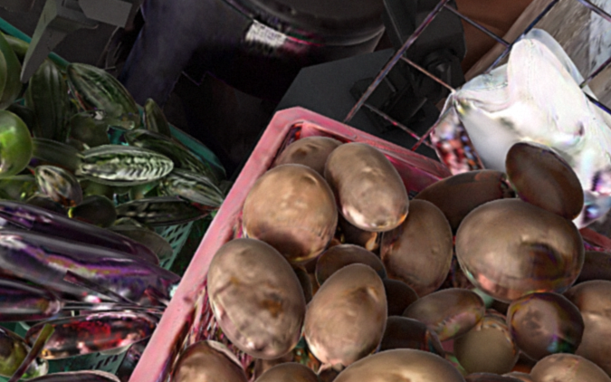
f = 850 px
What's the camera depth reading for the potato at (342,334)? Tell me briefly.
Maybe 48.5 centimeters.

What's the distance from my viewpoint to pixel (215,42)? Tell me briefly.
99.4 centimeters or so.

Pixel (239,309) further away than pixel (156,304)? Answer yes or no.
no

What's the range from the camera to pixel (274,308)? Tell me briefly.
Close to 50.0 centimeters.

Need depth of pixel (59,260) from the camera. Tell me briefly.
Roughly 56.2 centimeters.

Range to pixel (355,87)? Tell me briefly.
88.4 centimeters, roughly.

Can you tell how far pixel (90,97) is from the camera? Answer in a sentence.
It's about 70.8 centimeters away.

